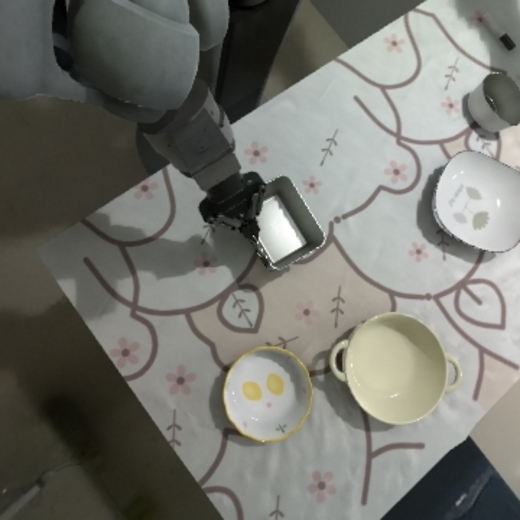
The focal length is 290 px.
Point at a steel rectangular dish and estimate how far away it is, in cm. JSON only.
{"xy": [295, 226], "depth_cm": 51.0}
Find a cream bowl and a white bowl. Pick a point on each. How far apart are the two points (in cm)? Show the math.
Cream bowl: at (392, 360), depth ~ 52.5 cm
White bowl: at (263, 395), depth ~ 49.9 cm
Difference in the image plane ~ 23.6 cm
Depth difference = 52.5 - 49.9 = 2.6 cm
Total distance = sqrt(difference in the image plane**2 + depth difference**2) = sqrt(23.6**2 + 2.6**2) = 23.7 cm
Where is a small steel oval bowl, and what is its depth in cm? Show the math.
Position in the image: (493, 103)
Edge pixels: (478, 85), (517, 124)
Apparent span = sqrt((517 - 478)**2 + (124 - 85)**2) = 55 px
True span ~ 10.9 cm
Depth = focal length * true span / apparent span = 290 * 10.9 / 55 = 57.5 cm
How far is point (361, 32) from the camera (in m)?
1.39
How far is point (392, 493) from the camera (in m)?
0.50
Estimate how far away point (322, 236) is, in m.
0.47
